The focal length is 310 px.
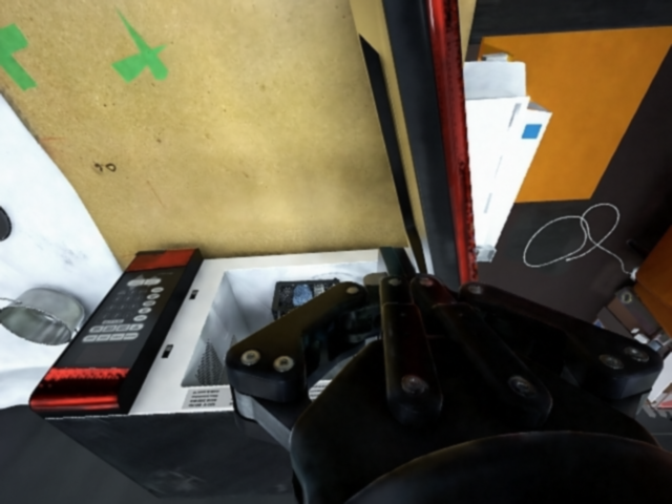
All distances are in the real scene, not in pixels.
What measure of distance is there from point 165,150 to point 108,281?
0.329 m

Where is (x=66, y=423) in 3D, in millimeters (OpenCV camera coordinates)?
(-307, 196, 357)

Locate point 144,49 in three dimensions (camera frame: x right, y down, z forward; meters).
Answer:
(-0.229, -0.242, 0.375)

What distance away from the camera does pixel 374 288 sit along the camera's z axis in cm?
13.3

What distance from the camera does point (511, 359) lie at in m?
0.081

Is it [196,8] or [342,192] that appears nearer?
[196,8]

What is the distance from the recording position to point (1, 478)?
69.6cm

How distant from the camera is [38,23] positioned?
1.175 ft

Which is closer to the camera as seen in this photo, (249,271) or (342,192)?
(342,192)

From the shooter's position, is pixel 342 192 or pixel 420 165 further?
pixel 342 192

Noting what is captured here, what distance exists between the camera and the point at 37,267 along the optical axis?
589mm

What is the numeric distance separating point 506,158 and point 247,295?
0.651m

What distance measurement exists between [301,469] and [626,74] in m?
1.515

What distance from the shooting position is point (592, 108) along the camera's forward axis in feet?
3.631

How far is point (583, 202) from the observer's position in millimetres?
1347

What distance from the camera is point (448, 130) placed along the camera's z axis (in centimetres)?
15.8

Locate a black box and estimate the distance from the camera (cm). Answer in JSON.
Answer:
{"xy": [275, 302], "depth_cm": 50.8}

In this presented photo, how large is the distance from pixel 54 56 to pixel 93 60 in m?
0.046

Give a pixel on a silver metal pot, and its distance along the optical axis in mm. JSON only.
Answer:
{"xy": [45, 321], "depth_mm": 668}
